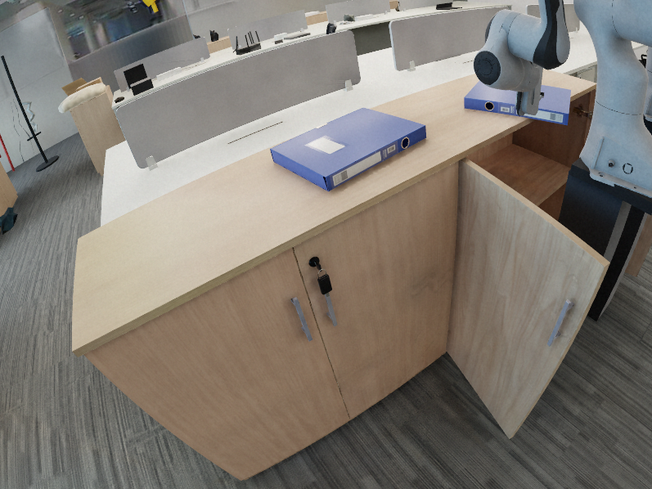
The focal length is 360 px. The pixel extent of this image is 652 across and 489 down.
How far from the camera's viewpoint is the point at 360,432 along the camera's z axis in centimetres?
118.8

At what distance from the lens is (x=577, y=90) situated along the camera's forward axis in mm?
1004

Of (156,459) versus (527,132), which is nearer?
(156,459)

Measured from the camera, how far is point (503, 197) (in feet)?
2.275

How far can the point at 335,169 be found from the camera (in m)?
0.739

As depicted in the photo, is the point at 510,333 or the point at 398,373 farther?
the point at 398,373

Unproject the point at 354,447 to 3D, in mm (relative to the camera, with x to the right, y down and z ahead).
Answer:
(98, 717, 1147)

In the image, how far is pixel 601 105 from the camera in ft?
1.740

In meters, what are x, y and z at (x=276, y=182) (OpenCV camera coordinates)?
(-0.114, -0.140, 0.818)

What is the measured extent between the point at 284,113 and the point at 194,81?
0.467m

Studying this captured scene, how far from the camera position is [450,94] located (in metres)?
1.091

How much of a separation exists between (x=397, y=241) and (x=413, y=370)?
637 millimetres

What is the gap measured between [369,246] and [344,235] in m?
0.082

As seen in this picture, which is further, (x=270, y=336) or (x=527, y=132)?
(x=527, y=132)

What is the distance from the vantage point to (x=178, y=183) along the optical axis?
1276mm

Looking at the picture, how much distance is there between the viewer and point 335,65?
1.660 metres

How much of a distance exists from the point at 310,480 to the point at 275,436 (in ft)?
0.883
